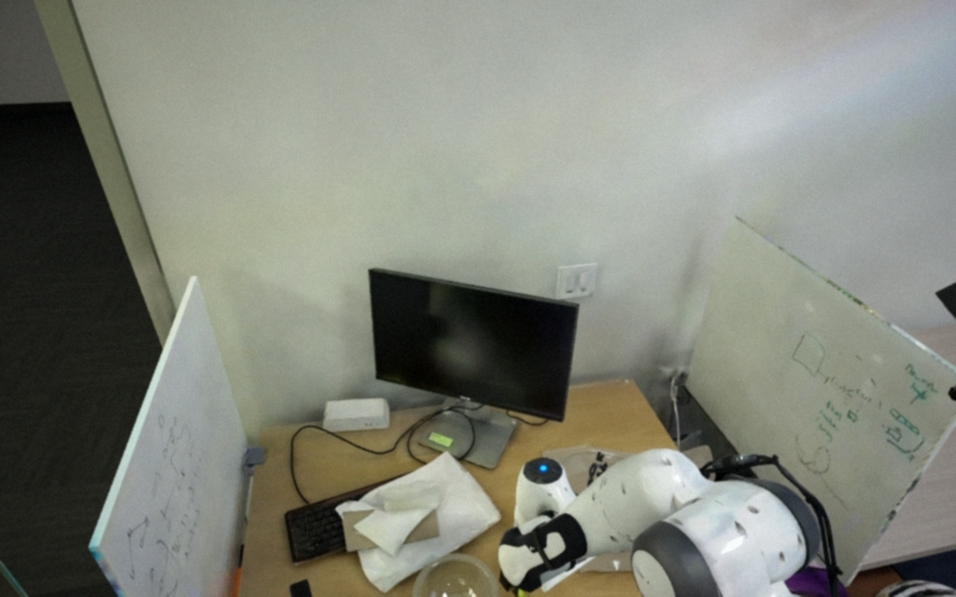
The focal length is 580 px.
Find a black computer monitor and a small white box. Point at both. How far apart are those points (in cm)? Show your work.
Black computer monitor: at (446, 338), depth ~ 147.1 cm
Small white box: at (363, 419), depth ~ 165.5 cm
Gap across the image ~ 34.7 cm
Depth gap = 165.5 - 147.1 = 18.4 cm
Total distance = sqrt(gap across the image**2 + depth gap**2) = sqrt(34.7**2 + 18.4**2) = 39.3 cm
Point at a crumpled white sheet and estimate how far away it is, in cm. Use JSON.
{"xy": [393, 527], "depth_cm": 135.9}
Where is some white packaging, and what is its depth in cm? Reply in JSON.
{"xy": [464, 495], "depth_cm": 144.4}
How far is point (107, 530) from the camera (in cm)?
81.8
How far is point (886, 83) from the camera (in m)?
1.551
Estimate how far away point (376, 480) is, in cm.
153.6
